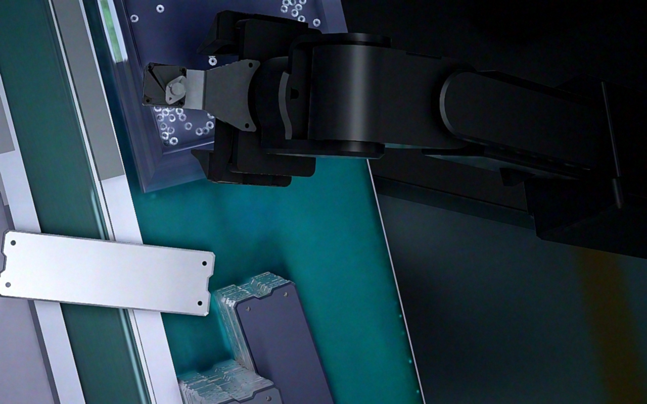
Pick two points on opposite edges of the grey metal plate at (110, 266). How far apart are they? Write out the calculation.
True size: about 16.0 cm
Edges: (3, 263), (208, 285)
Apparent size = sqrt((208 - 3)^2 + (285 - 263)^2) = 206 px
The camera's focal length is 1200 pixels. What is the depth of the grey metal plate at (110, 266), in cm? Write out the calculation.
Depth = focal length * true size / apparent size = 1200 * 16.0 / 206 = 93.2 cm
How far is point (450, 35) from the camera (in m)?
1.616
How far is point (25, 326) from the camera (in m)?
1.071
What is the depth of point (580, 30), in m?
1.680
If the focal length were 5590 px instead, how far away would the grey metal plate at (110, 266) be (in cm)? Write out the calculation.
Depth = focal length * true size / apparent size = 5590 * 16.0 / 206 = 434.2 cm
